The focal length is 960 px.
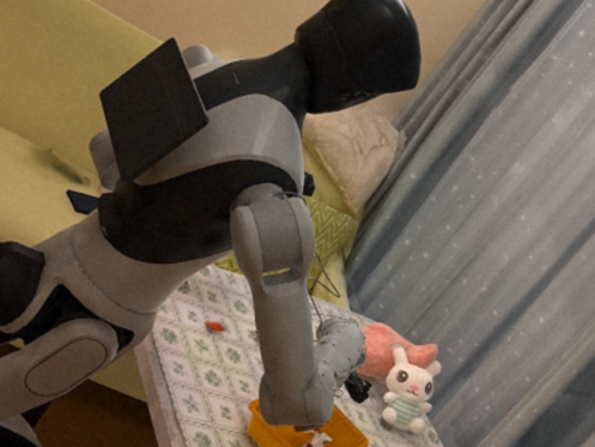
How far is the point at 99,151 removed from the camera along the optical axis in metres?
2.036

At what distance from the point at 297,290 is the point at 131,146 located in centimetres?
36.1

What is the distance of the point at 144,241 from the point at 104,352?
0.248 m

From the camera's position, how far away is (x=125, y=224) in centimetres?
171.5

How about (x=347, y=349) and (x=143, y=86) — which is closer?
(x=143, y=86)

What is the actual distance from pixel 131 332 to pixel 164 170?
1.331ft

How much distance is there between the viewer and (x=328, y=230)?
336.9cm

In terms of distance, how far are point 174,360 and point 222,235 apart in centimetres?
47.3

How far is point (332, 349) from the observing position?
180.6 centimetres

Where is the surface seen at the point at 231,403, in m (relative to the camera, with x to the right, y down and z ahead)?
(-0.138, 0.378, 2.057)

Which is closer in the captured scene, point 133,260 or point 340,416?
point 133,260

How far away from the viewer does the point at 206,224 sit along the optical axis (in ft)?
5.451

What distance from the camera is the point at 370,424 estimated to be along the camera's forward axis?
2338 mm

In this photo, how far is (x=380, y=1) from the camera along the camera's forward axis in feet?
5.240

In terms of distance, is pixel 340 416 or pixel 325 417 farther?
pixel 340 416

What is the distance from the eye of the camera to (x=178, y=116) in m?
1.573

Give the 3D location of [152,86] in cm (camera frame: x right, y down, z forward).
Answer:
(-24.8, -23.4, 166.7)
